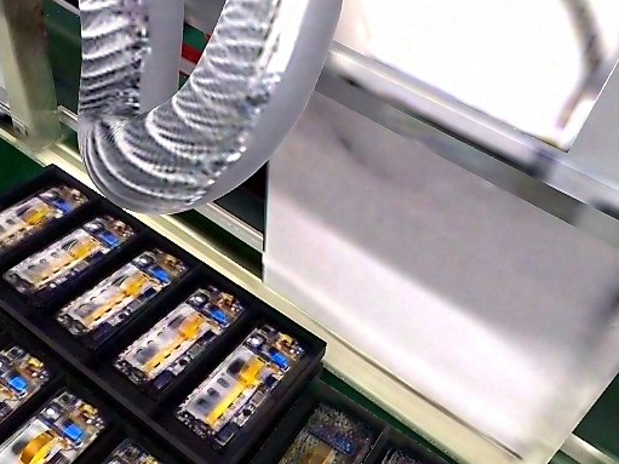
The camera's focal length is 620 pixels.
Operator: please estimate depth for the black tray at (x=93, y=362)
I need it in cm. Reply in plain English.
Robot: Roughly 71.3 centimetres.
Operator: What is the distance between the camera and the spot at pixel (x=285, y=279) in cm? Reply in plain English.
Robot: 81.7 centimetres or so.
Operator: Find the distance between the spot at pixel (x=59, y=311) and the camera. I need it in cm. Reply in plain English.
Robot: About 76.6 centimetres.
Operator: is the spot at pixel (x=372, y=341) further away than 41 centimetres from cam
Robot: yes
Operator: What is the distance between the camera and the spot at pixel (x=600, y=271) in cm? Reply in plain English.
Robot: Depth: 49.4 centimetres.
